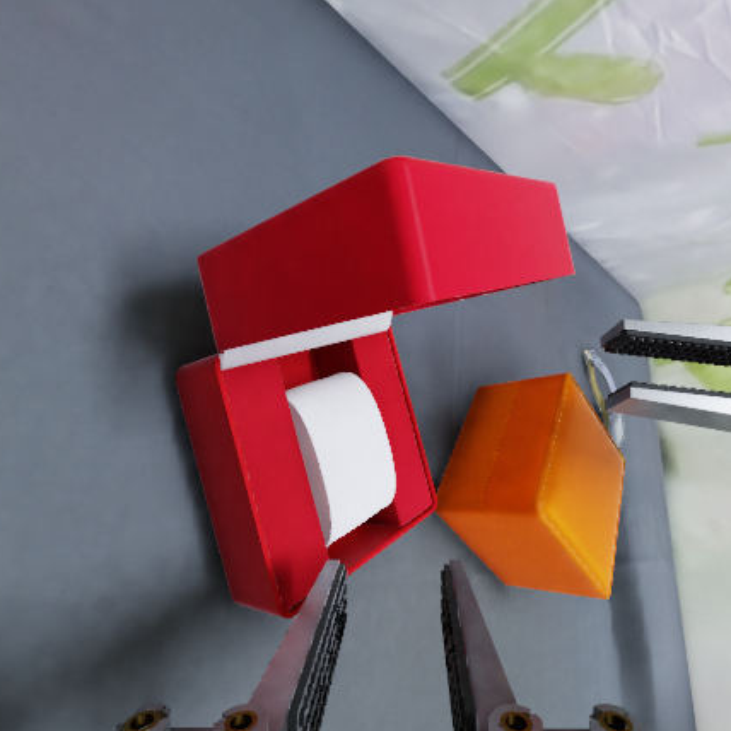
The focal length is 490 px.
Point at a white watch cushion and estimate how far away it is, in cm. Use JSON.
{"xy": [357, 429], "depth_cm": 21.8}
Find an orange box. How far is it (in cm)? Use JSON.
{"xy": [520, 439], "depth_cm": 30.0}
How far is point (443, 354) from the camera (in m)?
0.35
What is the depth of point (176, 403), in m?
0.20
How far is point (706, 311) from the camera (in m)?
0.66
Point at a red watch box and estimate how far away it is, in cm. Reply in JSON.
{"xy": [357, 229], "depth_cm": 12.6}
